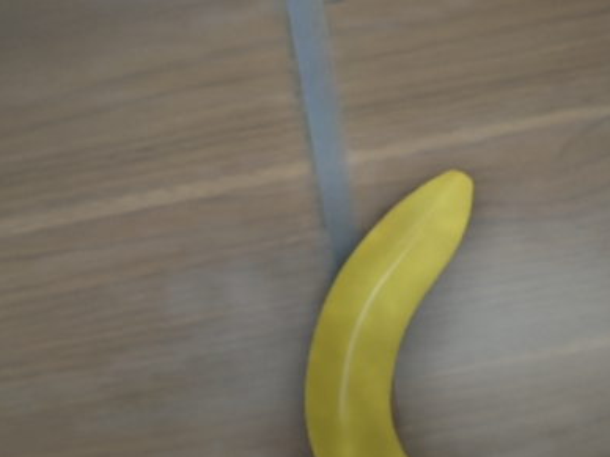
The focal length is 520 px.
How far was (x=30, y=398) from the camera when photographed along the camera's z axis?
26.5 centimetres

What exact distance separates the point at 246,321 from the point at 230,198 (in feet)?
0.201

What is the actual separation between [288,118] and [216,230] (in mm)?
67

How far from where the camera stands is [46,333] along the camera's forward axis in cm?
26.8

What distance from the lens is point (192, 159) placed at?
0.269 meters

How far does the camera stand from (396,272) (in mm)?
216

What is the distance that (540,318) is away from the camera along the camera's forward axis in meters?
0.238

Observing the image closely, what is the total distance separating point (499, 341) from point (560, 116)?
11.1 centimetres

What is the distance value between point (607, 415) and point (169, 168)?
0.784 feet

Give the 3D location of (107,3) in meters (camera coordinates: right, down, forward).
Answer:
(-0.104, -0.119, 0.285)

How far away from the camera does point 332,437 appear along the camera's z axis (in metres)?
0.212

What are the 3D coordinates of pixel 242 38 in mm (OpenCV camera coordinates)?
(-32, -97, 273)

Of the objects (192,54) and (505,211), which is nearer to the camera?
(505,211)

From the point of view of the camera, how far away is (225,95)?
27.0 cm

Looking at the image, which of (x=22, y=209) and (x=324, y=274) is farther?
(x=22, y=209)

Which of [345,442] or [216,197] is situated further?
[216,197]

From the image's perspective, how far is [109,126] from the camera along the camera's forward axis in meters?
0.276

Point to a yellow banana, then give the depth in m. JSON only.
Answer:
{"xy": [423, 233], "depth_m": 0.218}
